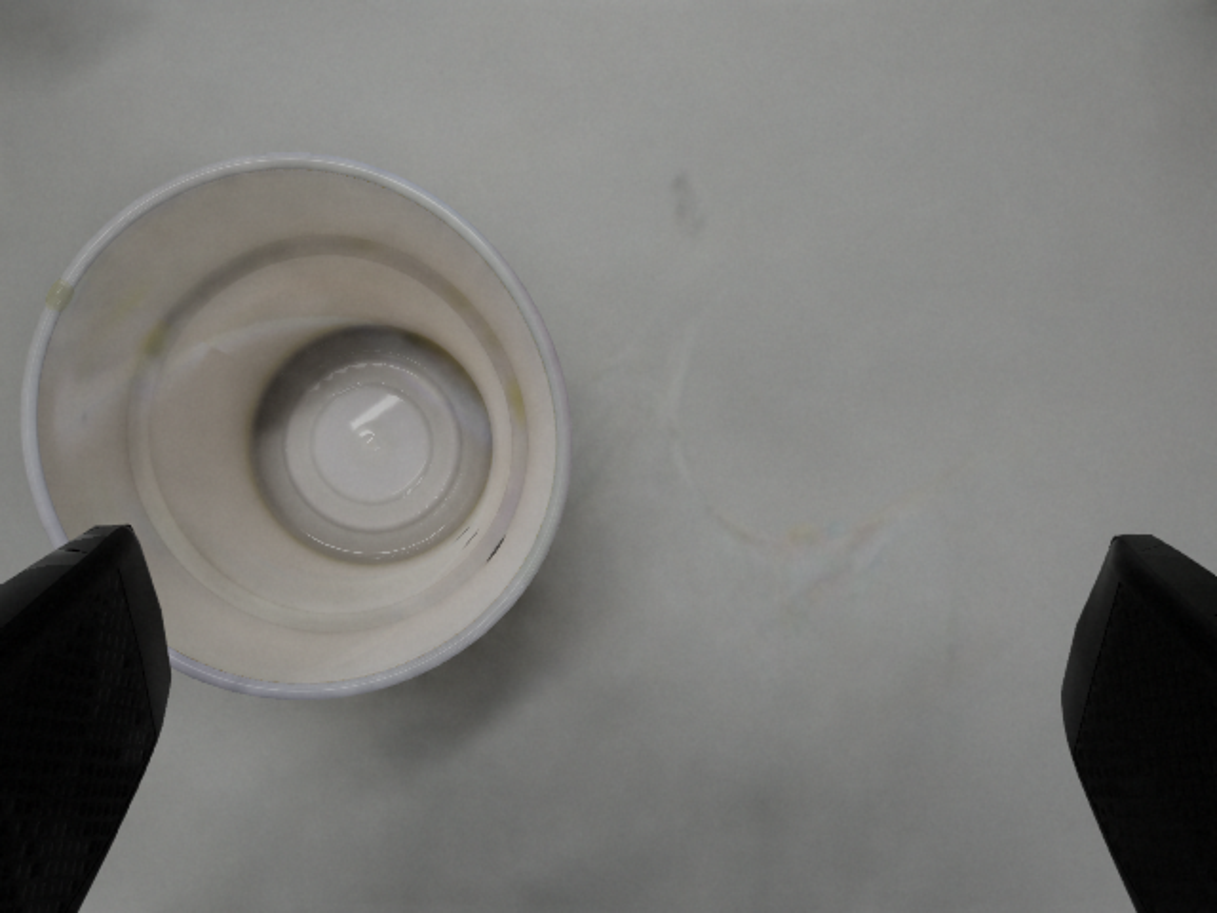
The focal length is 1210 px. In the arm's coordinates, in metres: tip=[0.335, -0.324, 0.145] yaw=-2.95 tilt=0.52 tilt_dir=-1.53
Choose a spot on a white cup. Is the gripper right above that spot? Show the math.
White cup: pixel (345, 482)
Going straight down, the gripper lands at: (567, 543)
Error right in the picture ~ -0.045 m
Error up in the picture ~ 0.012 m
Picture right, in the arm's axes = (cos(yaw), sin(yaw)) = (cos(-2.95), sin(-2.95)) = (-0.982, -0.190)
Picture up, in the arm's axes = (-sin(yaw), cos(yaw)) = (0.190, -0.982)
Move = error right * picture right + error up * picture up = -0.045 * (-0.982, -0.190) + 0.012 * (0.190, -0.982) = (0.046, -0.003) m
Target = tip + move = (0.335, -0.324) + (0.046, -0.003) = (0.381, -0.327) m
Length of the move = sqrt(0.046**2 + (-0.003)**2) = 0.046 m
Lined up (within 0.02 m)? 0.046 >= 0.02, so no
